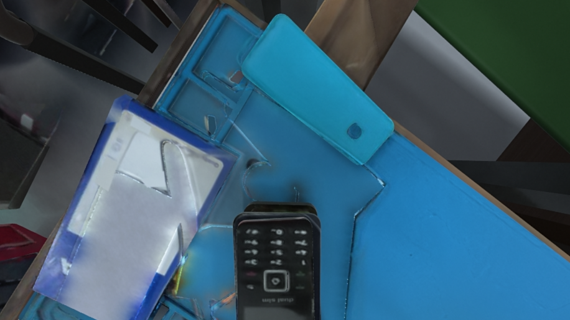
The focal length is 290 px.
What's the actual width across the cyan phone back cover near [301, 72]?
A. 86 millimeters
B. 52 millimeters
B
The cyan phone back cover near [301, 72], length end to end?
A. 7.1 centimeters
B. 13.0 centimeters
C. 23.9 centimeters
B
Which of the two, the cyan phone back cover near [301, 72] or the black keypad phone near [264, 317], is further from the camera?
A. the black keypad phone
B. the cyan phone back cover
B
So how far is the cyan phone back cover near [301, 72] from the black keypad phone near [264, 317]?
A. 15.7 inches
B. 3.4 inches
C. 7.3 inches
C
